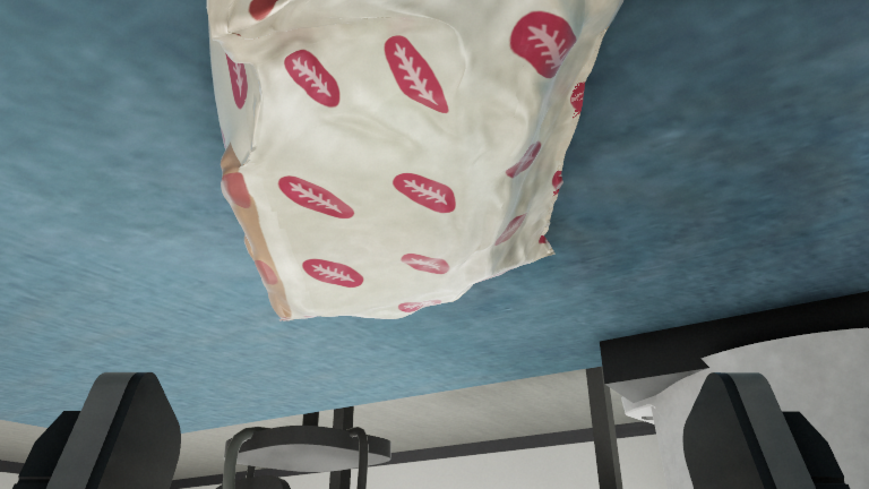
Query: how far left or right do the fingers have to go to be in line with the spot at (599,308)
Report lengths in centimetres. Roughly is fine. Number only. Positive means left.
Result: -7
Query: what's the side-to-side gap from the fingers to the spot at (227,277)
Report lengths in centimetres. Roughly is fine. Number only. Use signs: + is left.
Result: 8
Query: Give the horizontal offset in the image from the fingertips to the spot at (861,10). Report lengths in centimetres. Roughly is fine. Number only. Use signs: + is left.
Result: -9
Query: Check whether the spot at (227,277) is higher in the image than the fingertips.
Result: yes
